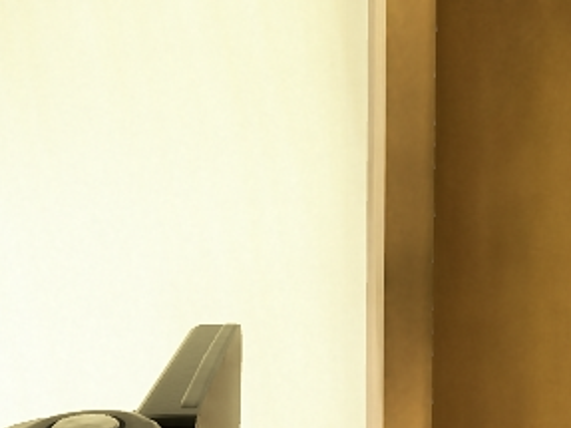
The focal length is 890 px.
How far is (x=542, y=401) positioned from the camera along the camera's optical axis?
165 millimetres

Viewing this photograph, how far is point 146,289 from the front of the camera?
6.79 inches

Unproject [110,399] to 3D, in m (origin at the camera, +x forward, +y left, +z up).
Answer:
(0.176, 0.033, -0.035)

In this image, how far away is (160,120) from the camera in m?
0.168

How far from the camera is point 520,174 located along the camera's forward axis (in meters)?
0.160

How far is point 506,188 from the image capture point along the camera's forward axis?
0.161 meters

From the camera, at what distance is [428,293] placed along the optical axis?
4.23 inches

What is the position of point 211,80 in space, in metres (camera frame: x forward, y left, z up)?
(0.166, 0.014, 0.025)

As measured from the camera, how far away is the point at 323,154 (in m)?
0.167

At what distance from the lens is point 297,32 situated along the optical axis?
0.164m

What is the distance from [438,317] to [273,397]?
0.036 meters

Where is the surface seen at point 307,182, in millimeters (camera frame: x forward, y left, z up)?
(168, -4, 6)

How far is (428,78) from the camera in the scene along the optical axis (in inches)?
4.10
